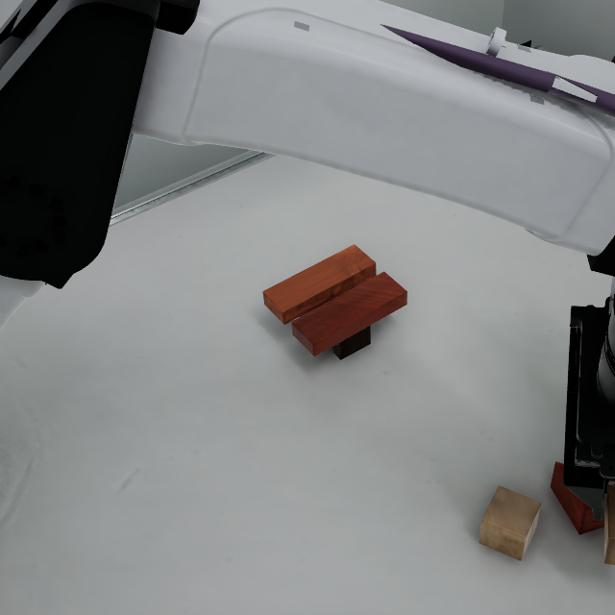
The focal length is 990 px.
**Question:** Give me the range from the camera to the small light brown cube at 504,523. No need to be exact. Reply in plain English.
**Answer:** Approximately 0.62 m.

**Question:** Can you tell how far the spot at 435,139 is from the camera? No need to be exact. Reply in plain English.
**Answer:** Its depth is about 0.35 m.

**Question:** Which object has the greater depth, the spot at 339,604 or the long red brown wood block at 363,309? Reply in plain English.
**Answer:** The long red brown wood block at 363,309 is the more distant one.

**Question:** What is the true 3D distance from the small light brown cube at 504,523 to the long red brown wood block at 363,309? No need to be exact. Reply in plain English.
**Answer:** Estimated: 0.20 m.

**Question:** More than 0.3 m between the camera and the spot at 393,378?
**Answer:** yes

**Question:** Which of the two, the spot at 230,502 or the spot at 123,332, is further from the camera? Reply in plain English.
**Answer:** The spot at 123,332 lies farther out.

**Question:** What's the distance from my viewpoint to the spot at 131,235? No need to be exact. Reply in plain English.
**Answer:** Close to 0.88 m.

**Question:** Checking: how far is the spot at 123,332 from the spot at 393,378? No need to be exact. Reply in plain English.
**Answer:** Looks like 0.22 m.

